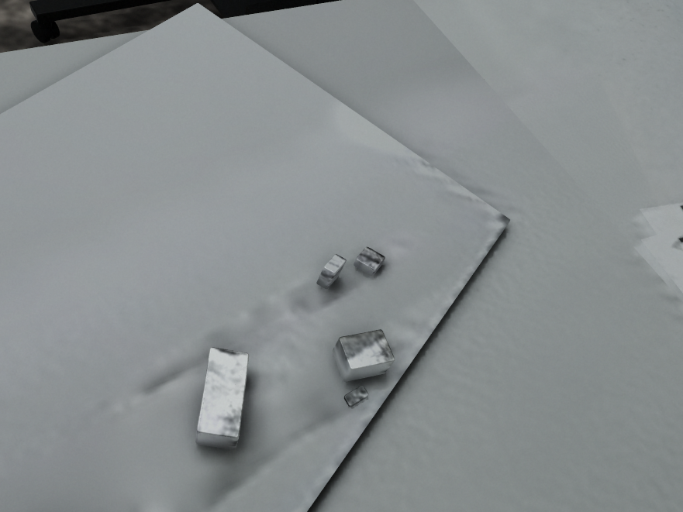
The small grey block @ (371, 259) or the large grey block @ (229, 386): which one is nearer the camera? The large grey block.
Pixel (259, 442) or pixel (174, 202): which one is nearer the camera? Pixel (259, 442).
Pixel (258, 417) or pixel (298, 92): which one is nearer the camera? Pixel (258, 417).
Pixel (626, 418) or pixel (293, 480): which one is nearer the camera? Pixel (293, 480).
i need the depth for pixel (432, 345) 15 in.
